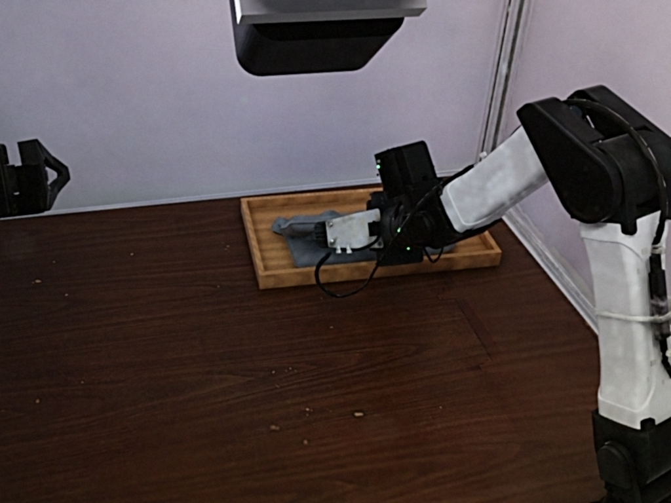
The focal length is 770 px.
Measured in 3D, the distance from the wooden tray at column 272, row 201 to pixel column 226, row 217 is 8.0 centimeters.
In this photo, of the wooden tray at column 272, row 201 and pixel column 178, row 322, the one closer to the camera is pixel column 178, row 322.
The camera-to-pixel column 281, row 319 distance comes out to 105.9 centimeters.
